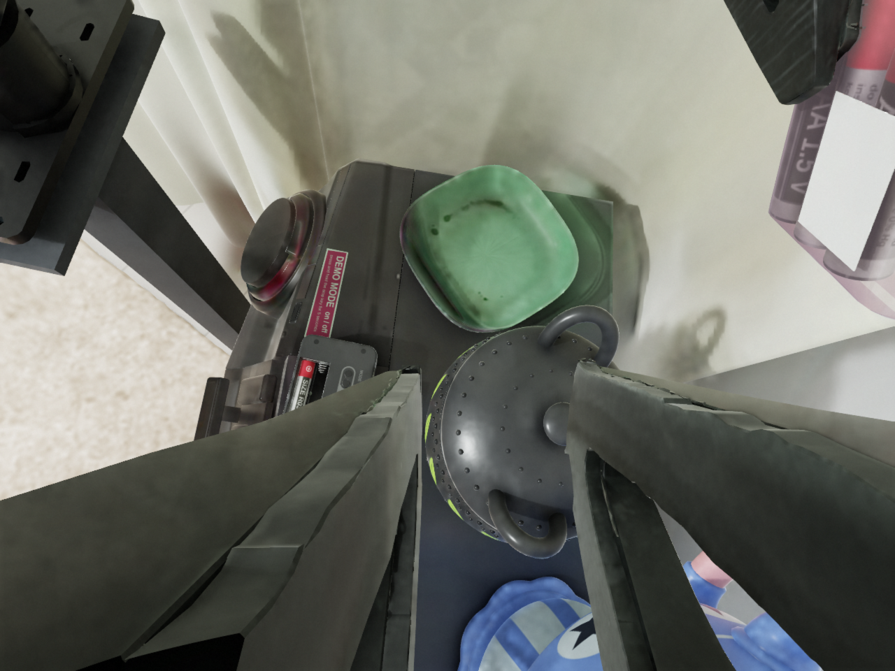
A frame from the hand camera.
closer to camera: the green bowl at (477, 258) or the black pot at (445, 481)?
Closer: the black pot
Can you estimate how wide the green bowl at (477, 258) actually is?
Looks like 134 mm.
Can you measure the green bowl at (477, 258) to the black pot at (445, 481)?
Roughly 214 mm.
